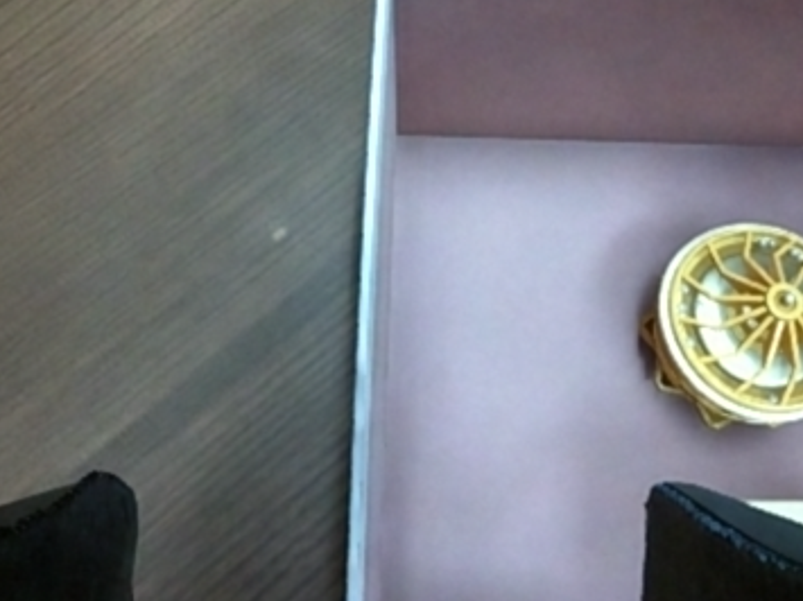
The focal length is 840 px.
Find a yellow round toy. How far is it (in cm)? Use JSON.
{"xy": [736, 285], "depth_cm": 20.9}
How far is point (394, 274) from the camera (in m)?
0.236
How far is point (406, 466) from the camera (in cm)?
21.8
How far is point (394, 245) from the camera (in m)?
0.239
